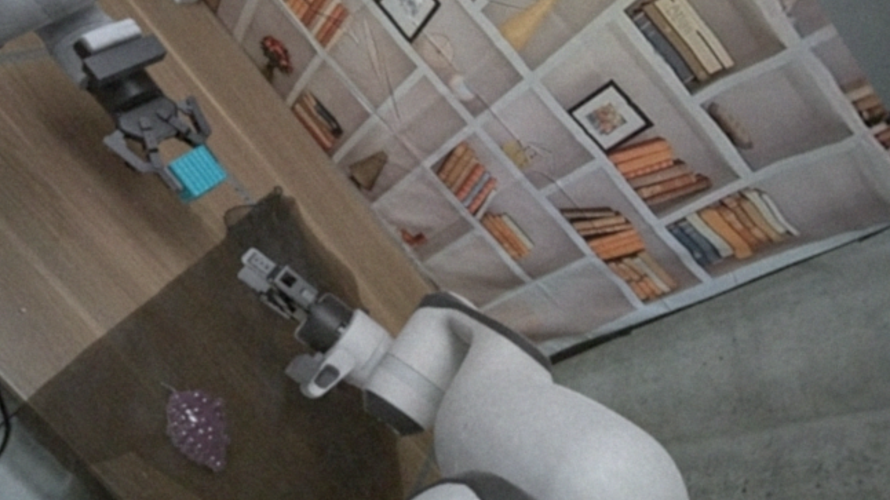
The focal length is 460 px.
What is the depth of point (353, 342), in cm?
60.2
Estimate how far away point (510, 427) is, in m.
0.279
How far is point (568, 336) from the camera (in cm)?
111.3
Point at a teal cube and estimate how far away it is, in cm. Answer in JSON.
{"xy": [199, 164], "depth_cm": 63.1}
